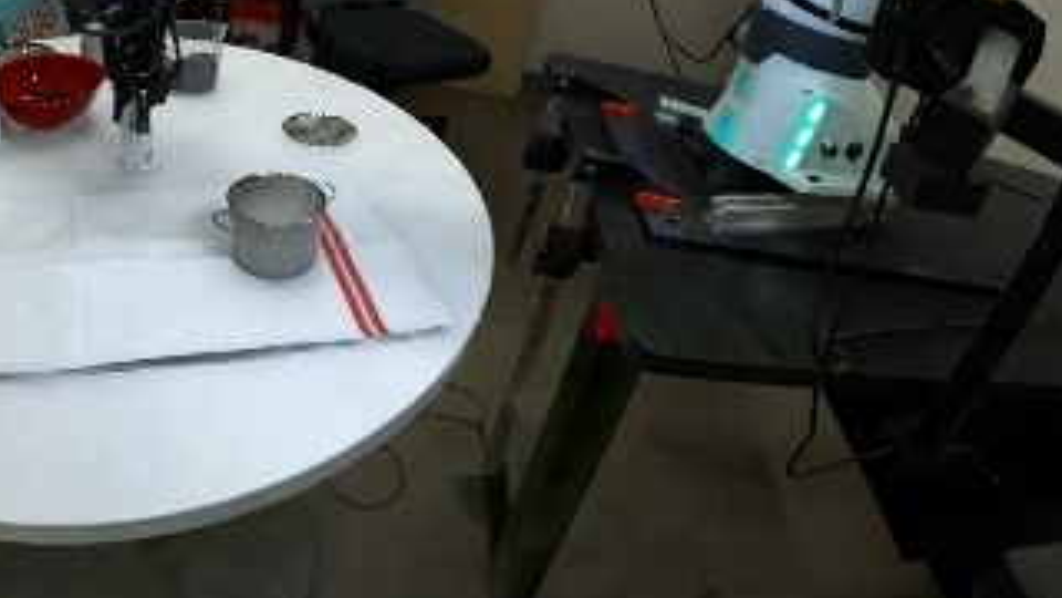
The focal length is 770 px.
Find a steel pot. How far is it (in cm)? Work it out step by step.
Pixel: (280, 207)
Edges: (228, 225), (321, 225)
Apparent size = 321 − 228 = 93 px
Physical size ≈ 8.7 cm
Distance from the camera = focal length × physical size / apparent size = 770 × 8.7 / 93 = 72.0 cm
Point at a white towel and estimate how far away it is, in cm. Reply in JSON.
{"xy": [41, 250], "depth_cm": 65.6}
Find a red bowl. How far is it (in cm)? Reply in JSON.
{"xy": [34, 68], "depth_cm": 89.7}
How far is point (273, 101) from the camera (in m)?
1.044
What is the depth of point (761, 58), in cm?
67.6
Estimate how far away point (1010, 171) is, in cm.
111.3
